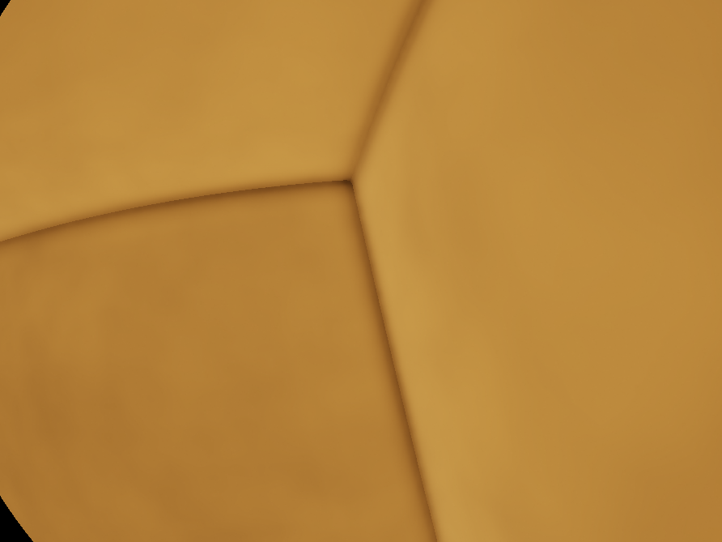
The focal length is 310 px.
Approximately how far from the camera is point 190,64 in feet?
0.247

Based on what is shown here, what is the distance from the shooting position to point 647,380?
0.032 meters

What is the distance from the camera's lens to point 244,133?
117mm

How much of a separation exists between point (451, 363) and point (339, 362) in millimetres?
66

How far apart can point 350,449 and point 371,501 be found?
33 millimetres

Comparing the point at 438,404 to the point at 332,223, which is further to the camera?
the point at 332,223

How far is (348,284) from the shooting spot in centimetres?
15.9

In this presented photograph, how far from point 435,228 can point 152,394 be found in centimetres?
14.9

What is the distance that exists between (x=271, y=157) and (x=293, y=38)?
0.221 feet

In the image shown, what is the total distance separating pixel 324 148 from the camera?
14.2cm

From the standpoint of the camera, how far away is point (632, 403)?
34 mm

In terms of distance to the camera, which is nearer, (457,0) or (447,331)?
(457,0)

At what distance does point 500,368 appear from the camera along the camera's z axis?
0.071m

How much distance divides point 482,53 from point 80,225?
21.2 centimetres

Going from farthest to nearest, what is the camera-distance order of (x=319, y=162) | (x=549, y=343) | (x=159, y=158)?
(x=319, y=162)
(x=159, y=158)
(x=549, y=343)

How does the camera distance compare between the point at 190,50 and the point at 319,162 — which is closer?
the point at 190,50

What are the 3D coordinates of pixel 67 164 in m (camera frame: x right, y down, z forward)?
(-0.136, -0.046, 0.091)

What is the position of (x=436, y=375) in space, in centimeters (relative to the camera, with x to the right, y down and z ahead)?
(2.7, 3.9, 10.8)

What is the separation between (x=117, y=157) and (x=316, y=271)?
0.375 ft

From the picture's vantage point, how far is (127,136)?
9.4 centimetres

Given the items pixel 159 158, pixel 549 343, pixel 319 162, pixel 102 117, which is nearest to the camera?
pixel 549 343

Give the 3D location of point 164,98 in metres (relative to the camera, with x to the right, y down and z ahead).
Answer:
(-0.073, -0.061, 0.085)

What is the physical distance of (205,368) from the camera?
132mm
